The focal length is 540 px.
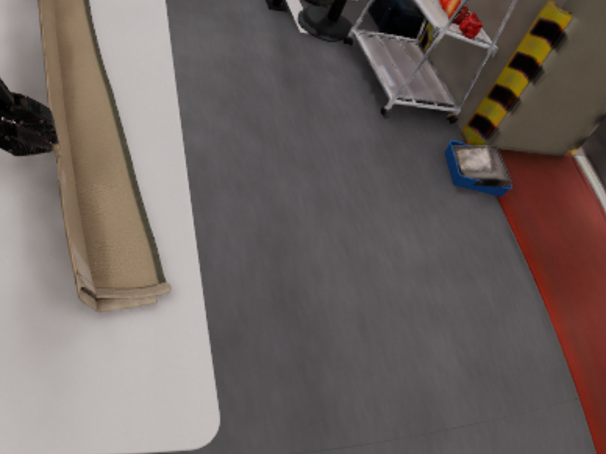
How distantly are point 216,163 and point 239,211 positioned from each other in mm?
219

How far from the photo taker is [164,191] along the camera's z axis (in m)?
0.74

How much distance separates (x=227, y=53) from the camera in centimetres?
227.6

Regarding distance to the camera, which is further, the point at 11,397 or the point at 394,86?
the point at 394,86

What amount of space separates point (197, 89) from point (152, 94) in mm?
1281

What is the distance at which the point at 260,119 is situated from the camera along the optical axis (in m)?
2.08

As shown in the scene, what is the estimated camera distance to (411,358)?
1.68 m

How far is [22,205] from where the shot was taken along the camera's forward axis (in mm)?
654

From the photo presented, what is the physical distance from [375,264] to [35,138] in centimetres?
140.1

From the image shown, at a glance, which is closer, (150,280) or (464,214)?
(150,280)

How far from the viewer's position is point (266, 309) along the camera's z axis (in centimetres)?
160.3

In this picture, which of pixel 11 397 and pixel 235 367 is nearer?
pixel 11 397

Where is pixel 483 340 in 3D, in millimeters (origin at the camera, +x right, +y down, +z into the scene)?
(646, 397, 1815)

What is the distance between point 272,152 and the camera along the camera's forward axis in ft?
6.56

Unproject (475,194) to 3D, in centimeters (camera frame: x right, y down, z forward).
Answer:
(75.3, -13.9, 226.4)

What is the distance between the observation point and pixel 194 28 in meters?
2.32

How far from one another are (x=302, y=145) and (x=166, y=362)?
5.090 feet
